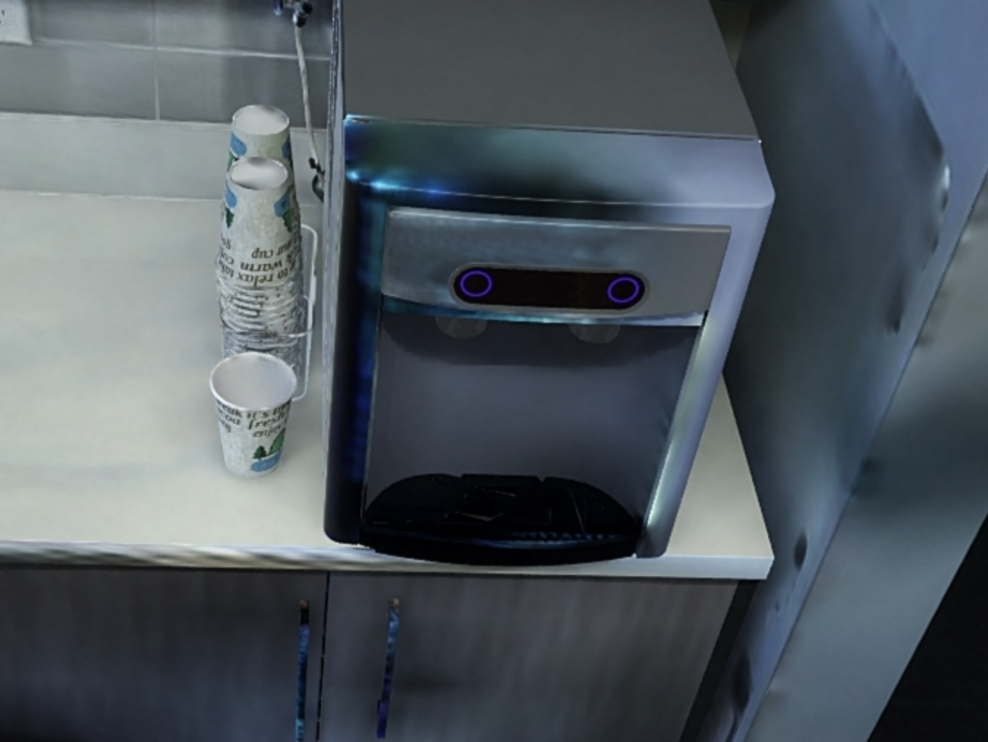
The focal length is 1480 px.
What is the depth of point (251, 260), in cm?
153.2
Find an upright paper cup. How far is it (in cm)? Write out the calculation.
Location: (247, 411)
Edges: (247, 351), (271, 473)
Apparent size = sqrt((271 - 247)^2 + (473 - 351)^2) = 124 px
True size: about 13.3 cm
Distance from the camera = focal length * true size / apparent size = 1480 * 13.3 / 124 = 158.7 cm
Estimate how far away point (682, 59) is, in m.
1.38
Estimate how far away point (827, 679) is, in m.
1.66
